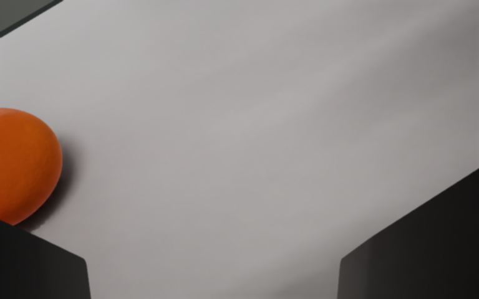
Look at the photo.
[request] State the distance between the gripper fingertips and the spot at <64, 139>. Use cm. Return JSON.
[reply] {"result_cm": 22.2}
[request] Moving forward 20 centimeters along where it's aimed, does the hand stay short of the spot at <234, 243>? Return JSON.
[reply] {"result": false}
[request] Check the distance from my fingertips to the spot at <237, 144>. Use cm. Return JSON.
[reply] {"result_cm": 14.0}
